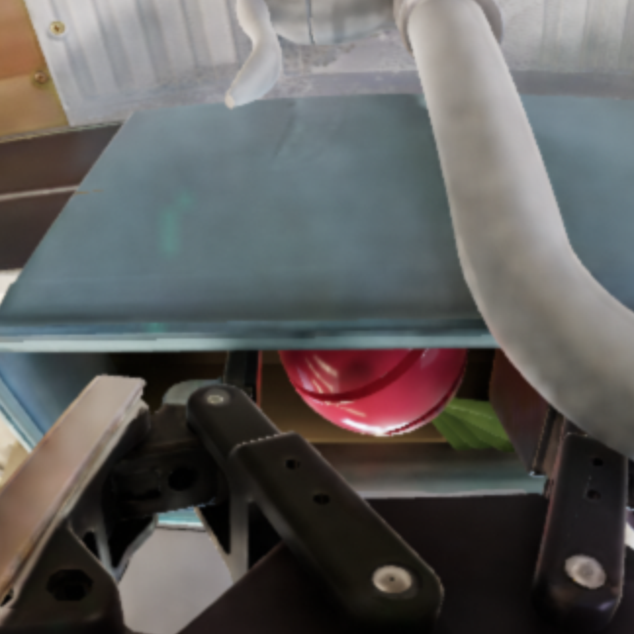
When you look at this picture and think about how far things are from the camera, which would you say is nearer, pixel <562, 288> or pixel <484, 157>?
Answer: pixel <562, 288>
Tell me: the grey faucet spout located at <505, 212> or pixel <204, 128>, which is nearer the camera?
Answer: grey faucet spout located at <505, 212>
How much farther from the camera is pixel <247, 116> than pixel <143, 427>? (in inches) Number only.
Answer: 4
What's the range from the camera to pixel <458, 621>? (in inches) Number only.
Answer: 3
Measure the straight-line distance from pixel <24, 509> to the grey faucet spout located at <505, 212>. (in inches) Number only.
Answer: 3
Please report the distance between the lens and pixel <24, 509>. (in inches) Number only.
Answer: 3
